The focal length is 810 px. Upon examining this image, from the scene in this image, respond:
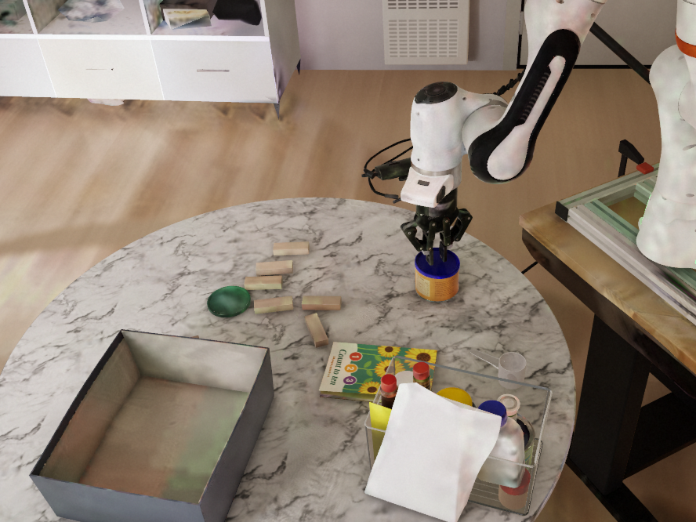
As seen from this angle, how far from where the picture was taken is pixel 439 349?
4.827 feet

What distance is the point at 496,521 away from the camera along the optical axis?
119.6 cm

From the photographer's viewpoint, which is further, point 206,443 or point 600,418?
point 600,418

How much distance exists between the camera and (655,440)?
6.795ft

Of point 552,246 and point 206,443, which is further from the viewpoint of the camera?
point 552,246

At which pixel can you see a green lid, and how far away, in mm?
(232, 300), 1604 mm

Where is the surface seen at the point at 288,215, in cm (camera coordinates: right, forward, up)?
(-13.3, 181.9, 10.1)

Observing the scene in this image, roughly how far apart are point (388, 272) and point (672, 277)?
1.798 feet

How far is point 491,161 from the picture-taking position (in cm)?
127.5

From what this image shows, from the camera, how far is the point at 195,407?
1397 millimetres

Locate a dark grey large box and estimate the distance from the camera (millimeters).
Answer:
(203, 415), 1383 millimeters

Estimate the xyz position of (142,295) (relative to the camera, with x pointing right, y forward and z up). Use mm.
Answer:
(-417, 1640, -71)

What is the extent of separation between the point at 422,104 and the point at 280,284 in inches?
19.47

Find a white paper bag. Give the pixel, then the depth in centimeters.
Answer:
[422, 473], 116.7 centimeters

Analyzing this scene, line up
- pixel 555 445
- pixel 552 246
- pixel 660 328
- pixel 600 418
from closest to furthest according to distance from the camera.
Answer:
pixel 555 445, pixel 660 328, pixel 552 246, pixel 600 418

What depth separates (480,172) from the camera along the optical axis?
129.8 centimetres

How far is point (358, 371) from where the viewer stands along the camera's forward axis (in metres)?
1.429

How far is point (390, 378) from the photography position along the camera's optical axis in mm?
1180

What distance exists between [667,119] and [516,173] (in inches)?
14.14

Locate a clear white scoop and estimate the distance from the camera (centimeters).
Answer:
(509, 370), 141.9 centimeters

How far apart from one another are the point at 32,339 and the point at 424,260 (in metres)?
0.771
